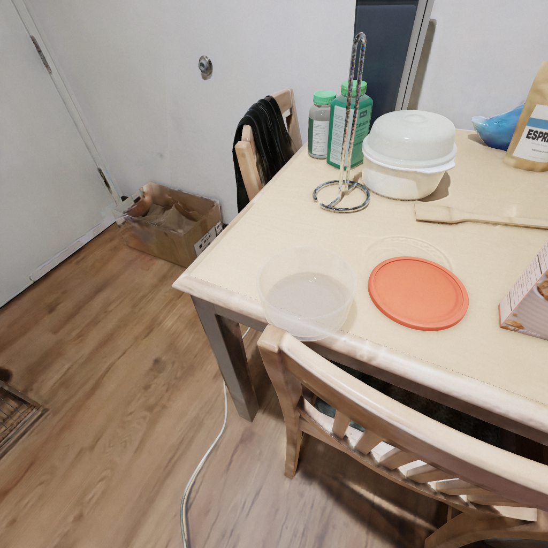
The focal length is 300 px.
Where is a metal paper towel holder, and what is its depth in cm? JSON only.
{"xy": [348, 107], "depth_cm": 57.2}
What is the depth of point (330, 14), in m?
0.925
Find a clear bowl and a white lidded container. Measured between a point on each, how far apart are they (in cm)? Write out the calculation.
Clear bowl: at (290, 278), depth ≈ 54.0 cm
White lidded container: at (417, 182), depth ≈ 66.5 cm
Gap across the image ≈ 35.5 cm
Depth gap = 66.5 - 54.0 = 12.5 cm
Total distance = √(gap across the image² + depth gap²) = √(35.5² + 12.5²) = 37.6 cm
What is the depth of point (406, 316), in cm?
47.8
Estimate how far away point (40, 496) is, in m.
0.998
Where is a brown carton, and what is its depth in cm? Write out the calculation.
Position in the image: (176, 220)
Edge pixels: (154, 256), (178, 190)
Apparent size = √((178 - 154)² + (256 - 190)²) = 70 px
Actual size ≈ 41.3 cm
Distance from the camera = focal length · actual size / apparent size = 300 · 41.3 / 70 = 177.0 cm
